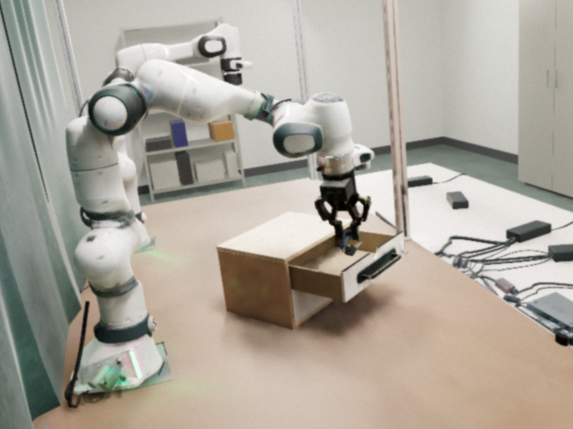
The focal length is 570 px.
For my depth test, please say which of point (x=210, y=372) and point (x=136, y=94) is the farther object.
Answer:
point (x=210, y=372)
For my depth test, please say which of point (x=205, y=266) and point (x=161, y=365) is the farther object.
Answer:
point (x=205, y=266)
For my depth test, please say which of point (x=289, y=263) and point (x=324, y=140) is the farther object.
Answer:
point (x=289, y=263)
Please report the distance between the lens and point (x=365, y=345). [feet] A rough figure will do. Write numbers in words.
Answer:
five feet
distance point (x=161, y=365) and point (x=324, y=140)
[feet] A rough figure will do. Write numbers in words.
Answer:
two feet
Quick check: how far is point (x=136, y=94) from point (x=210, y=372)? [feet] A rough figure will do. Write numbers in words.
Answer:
two feet
